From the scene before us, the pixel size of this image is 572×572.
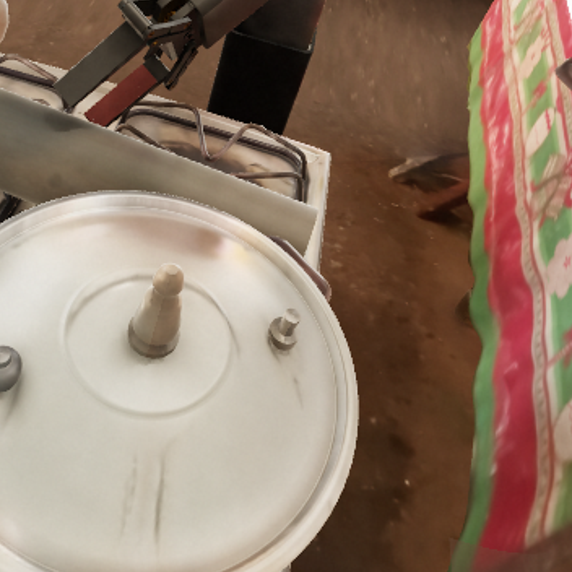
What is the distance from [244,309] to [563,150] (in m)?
0.98

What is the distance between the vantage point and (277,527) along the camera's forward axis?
0.35 metres

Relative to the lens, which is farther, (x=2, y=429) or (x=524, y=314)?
(x=524, y=314)

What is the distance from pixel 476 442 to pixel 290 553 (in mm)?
919

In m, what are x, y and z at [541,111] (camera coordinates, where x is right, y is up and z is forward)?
(0.497, 0.351, 1.342)

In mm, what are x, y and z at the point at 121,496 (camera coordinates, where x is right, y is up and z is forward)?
(-78, -95, 324)

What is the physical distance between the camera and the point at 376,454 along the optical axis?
1624 mm

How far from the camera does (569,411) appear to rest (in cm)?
95.6

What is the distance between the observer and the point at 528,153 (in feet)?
4.40

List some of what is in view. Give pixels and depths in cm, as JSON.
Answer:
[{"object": "silver pressure cooker lid", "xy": [203, 452], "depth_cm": 34.1}, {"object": "table", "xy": [556, 385], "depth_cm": 100.4}, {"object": "tablecloth skirt", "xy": [499, 112], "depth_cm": 157.9}]

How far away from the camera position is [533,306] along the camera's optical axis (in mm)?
1141

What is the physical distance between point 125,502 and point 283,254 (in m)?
0.19

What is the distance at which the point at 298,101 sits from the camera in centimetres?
235.9

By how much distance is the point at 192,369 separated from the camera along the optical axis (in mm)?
355

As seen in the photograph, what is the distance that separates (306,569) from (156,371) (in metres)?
1.19

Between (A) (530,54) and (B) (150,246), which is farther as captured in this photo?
(A) (530,54)

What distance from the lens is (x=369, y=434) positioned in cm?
164.8

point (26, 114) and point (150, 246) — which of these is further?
point (26, 114)
